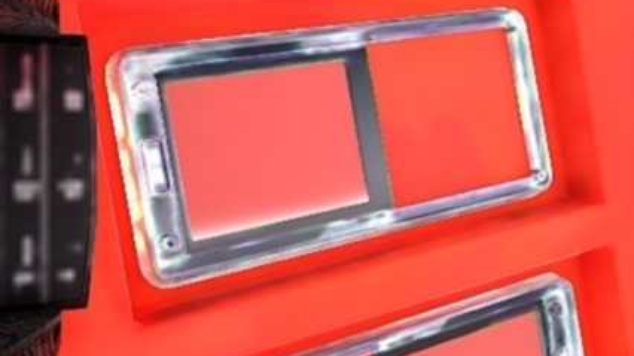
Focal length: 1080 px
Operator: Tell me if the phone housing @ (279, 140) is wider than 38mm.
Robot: Yes
